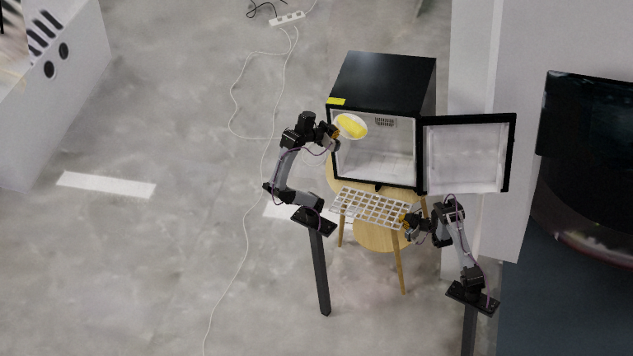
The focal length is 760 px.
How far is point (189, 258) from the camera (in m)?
4.324
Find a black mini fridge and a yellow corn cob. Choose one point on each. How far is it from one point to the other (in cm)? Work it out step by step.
Black mini fridge: pixel (390, 156), depth ~ 365.4 cm
Yellow corn cob: pixel (352, 128), depth ~ 317.0 cm
Offset across the image ~ 23.1 cm
Depth offset = 365.4 - 317.0 = 48.4 cm
Distance = sqrt(offset across the image**2 + depth offset**2) = sqrt(23.1**2 + 48.4**2) = 53.6 cm
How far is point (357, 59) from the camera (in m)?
3.521
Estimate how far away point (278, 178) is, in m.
3.068
